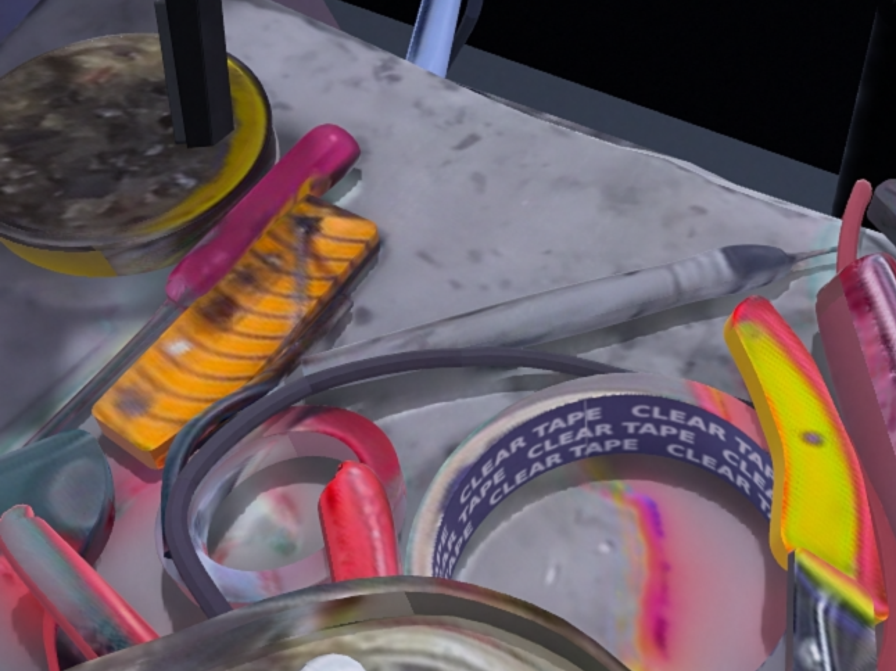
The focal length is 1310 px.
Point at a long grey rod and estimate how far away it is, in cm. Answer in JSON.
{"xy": [540, 312], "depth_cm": 36.2}
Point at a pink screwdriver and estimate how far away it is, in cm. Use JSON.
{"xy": [218, 250], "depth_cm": 37.8}
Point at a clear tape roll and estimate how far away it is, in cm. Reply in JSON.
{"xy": [527, 451], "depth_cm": 33.6}
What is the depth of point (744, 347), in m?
0.32
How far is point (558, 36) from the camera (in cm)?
186.8
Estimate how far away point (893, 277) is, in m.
0.34
